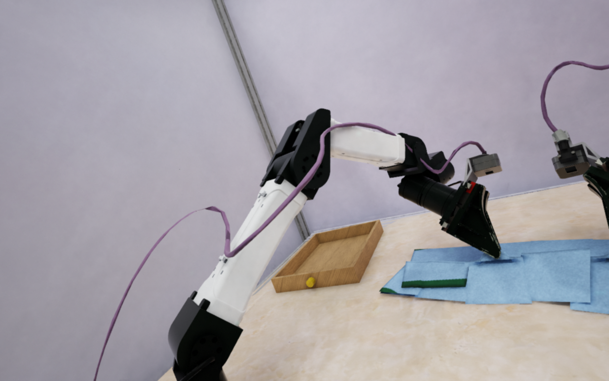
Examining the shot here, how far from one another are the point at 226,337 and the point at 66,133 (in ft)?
1.71

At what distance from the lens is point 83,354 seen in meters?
0.54

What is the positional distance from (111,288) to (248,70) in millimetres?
823

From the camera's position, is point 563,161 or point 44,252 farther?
point 44,252

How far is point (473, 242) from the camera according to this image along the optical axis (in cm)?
53.0

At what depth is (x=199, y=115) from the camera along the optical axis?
0.90 meters

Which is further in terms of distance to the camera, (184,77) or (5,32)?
(184,77)

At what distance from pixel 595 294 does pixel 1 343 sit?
0.83m

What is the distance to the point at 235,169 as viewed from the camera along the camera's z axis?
0.97 metres

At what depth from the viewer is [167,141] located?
78.8 centimetres

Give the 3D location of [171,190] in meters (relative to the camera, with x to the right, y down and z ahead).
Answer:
(-0.331, 0.001, 0.763)

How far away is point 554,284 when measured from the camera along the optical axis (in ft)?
1.39

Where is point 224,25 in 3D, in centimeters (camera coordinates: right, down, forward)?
(-28.3, -58.3, 108.3)

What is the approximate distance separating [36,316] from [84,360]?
0.11 metres

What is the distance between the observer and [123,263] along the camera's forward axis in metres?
0.63

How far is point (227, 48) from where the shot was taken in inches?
42.68

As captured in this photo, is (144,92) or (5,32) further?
(144,92)

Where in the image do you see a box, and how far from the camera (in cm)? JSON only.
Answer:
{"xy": [350, 263], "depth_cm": 77.0}
